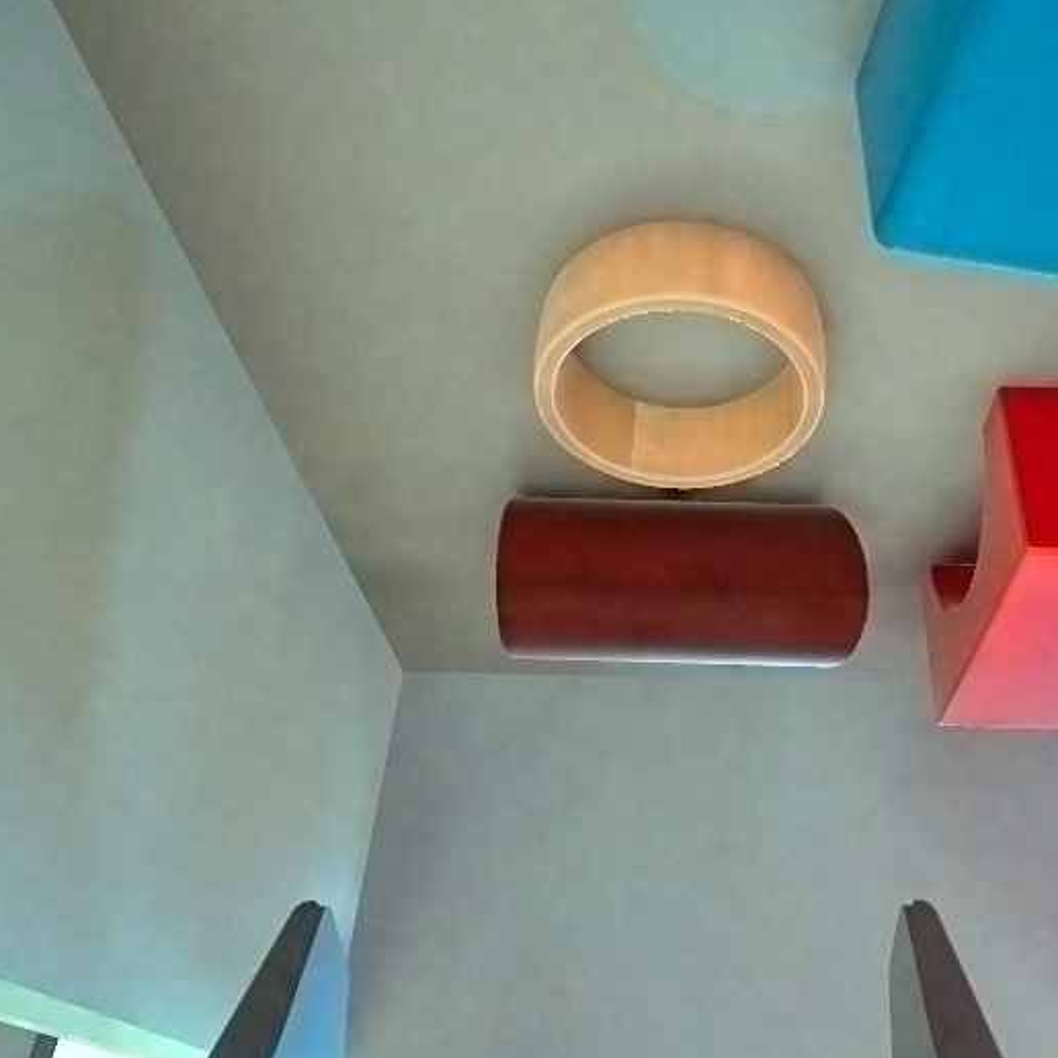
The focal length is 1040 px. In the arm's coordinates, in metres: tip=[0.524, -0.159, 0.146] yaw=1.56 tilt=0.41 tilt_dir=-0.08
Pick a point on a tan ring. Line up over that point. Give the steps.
Tan ring: pixel (599, 431)
Spot straight below the gripper: (655, 310)
Error right in the image: about -0.008 m
Error up in the image: about -0.015 m
Image right, in the arm's axes = (cos(yaw), sin(yaw)) = (cos(1.56), sin(1.56)) = (0.011, 1.000)
Image up, in the arm's axes = (-sin(yaw), cos(yaw)) = (-1.000, 0.011)
Move = error right * image right + error up * image up = -0.008 * (0.011, 1.000) + (-0.015) * (-1.000, 0.011) = (0.015, -0.008) m
Target = tip + move = (0.524, -0.159) + (0.015, -0.008) = (0.539, -0.167) m
Distance to move = sqrt(0.015^2 + (-0.008)^2) = 0.017 m
Lined up to begin with (within 0.02 m)? 0.017 < 0.02, so yes
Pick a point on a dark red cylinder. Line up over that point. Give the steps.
Dark red cylinder: pixel (638, 591)
Spot straight below the gripper: (655, 310)
Error right in the image: about -0.002 m
Error up in the image: about -0.039 m
Image right, in the arm's axes = (cos(yaw), sin(yaw)) = (cos(1.56), sin(1.56)) = (0.011, 1.000)
Image up, in the arm's axes = (-sin(yaw), cos(yaw)) = (-1.000, 0.011)
Move = error right * image right + error up * image up = -0.002 * (0.011, 1.000) + (-0.039) * (-1.000, 0.011) = (0.039, -0.002) m
Target = tip + move = (0.524, -0.159) + (0.039, -0.002) = (0.563, -0.161) m
Distance to move = sqrt(0.039^2 + (-0.002)^2) = 0.039 m
Lined up to begin with (within 0.02 m)? 0.039 >= 0.02, so no
